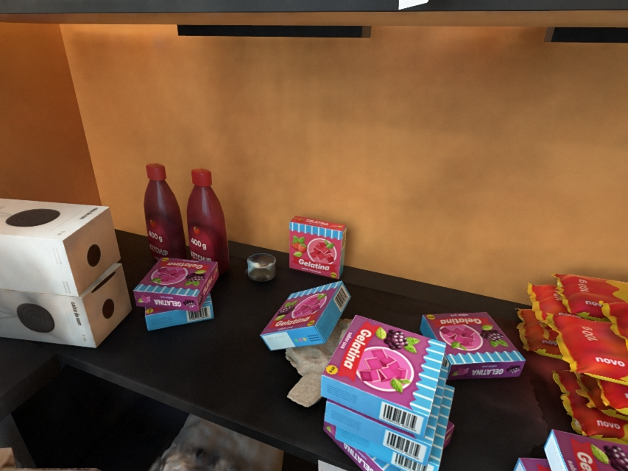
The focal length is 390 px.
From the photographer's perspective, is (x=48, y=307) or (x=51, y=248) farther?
(x=48, y=307)

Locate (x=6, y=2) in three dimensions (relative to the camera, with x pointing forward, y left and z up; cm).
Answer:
(26.5, 22.1, 16.7)

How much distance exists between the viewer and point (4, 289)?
1.460ft

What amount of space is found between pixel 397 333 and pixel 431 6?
0.277 m

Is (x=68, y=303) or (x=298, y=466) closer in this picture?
(x=68, y=303)

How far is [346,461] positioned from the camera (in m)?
0.364

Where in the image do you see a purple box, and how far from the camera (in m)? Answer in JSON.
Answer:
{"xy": [173, 291], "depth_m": 0.502}

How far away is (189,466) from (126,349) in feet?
0.669

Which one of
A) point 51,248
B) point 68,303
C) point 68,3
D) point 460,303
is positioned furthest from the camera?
point 460,303

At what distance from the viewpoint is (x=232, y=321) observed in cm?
53.3

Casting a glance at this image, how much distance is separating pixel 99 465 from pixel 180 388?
253 mm

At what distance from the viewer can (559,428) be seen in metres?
0.410

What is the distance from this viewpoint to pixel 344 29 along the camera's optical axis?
1.558 ft

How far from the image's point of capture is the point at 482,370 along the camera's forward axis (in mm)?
457

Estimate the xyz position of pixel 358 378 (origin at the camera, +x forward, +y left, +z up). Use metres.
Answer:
(0.323, -0.037, -0.119)

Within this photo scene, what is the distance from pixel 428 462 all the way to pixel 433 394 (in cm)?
5.7

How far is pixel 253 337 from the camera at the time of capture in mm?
506

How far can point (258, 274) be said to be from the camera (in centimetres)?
61.3
